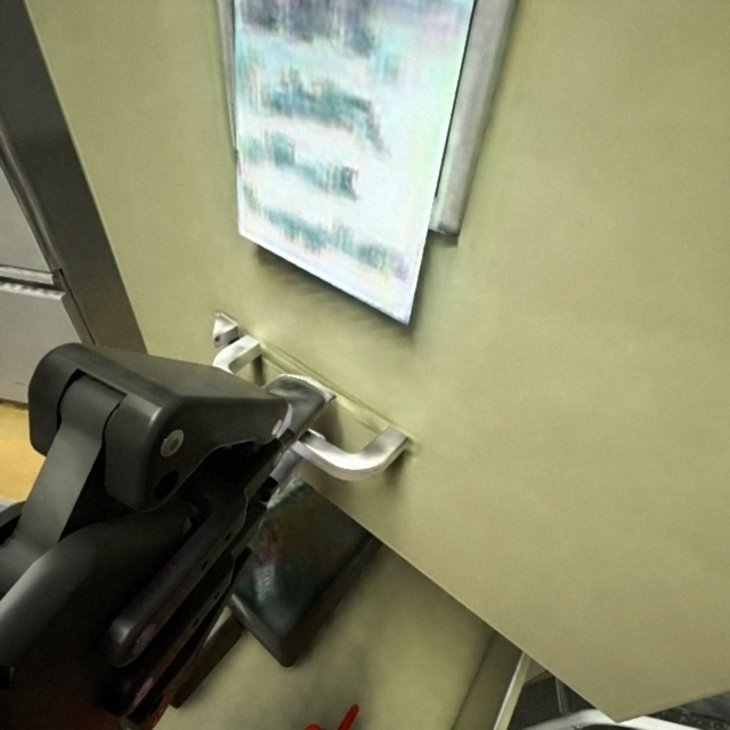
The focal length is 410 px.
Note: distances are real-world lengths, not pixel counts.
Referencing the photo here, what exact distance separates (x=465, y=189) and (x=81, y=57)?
0.595 ft

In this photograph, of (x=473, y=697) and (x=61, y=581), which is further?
(x=473, y=697)

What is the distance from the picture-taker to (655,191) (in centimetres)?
7.9

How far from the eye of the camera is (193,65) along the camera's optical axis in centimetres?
13.5

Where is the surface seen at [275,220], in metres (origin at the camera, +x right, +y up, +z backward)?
(-0.030, 0.049, -0.139)

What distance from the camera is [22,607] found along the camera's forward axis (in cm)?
6.2

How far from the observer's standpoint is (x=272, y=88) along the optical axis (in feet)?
0.381

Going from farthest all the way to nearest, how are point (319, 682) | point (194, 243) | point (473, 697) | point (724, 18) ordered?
point (319, 682), point (473, 697), point (194, 243), point (724, 18)

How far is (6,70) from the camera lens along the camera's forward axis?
456mm

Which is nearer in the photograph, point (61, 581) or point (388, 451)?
point (61, 581)

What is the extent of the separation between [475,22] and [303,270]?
91 millimetres

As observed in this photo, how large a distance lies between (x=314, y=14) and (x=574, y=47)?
0.062 metres

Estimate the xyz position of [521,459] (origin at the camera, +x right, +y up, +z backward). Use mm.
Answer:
(52, -31, -135)

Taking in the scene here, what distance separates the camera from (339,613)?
18.77 inches

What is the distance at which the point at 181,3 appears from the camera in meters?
0.125

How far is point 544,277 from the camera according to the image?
10.0 cm

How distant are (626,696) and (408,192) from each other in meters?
0.210
